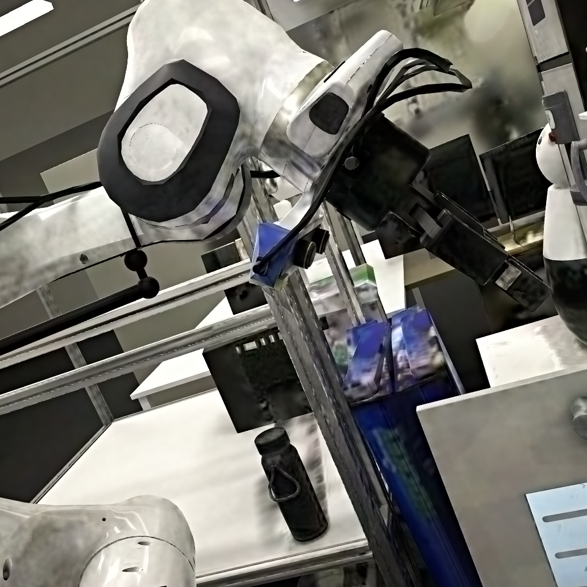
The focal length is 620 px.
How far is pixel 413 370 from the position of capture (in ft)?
4.01

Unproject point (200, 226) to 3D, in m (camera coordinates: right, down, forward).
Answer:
(-0.074, -0.054, 0.500)

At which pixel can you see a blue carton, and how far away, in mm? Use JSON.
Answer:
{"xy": [435, 379], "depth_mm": 1214}

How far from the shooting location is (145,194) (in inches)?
16.95

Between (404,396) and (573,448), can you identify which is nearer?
(573,448)

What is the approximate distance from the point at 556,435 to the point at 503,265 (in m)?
0.12

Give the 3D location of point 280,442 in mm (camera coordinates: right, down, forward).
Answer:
(-27, 304, 1267)

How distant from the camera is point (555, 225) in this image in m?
1.28

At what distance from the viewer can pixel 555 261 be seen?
4.255ft

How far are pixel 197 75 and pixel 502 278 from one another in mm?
254

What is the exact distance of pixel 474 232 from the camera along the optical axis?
1.344ft

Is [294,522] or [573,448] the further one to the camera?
[294,522]

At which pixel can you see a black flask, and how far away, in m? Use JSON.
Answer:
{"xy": [290, 498], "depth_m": 1.273}

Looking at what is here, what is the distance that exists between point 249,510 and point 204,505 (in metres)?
0.17

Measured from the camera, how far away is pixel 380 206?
17.39 inches

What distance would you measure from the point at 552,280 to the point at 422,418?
39.97 inches

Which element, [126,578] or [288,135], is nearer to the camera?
[288,135]

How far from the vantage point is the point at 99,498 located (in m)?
1.92

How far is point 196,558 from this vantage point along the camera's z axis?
4.578ft
